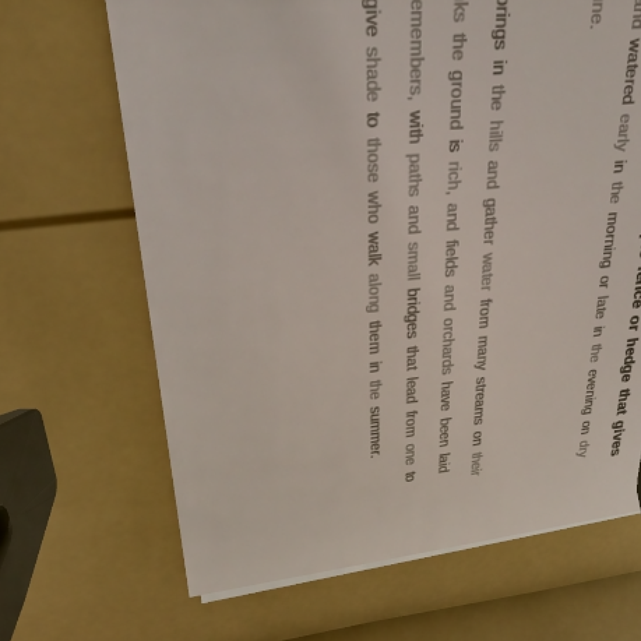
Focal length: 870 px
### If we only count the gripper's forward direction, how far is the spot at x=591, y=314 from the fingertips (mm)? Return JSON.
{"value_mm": 82}

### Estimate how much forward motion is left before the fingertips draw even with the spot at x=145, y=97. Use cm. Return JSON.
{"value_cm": 5.6}

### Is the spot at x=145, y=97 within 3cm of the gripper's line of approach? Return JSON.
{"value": false}

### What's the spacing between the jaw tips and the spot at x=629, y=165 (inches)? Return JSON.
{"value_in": 4.0}

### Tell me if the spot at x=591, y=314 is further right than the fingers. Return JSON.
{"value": true}

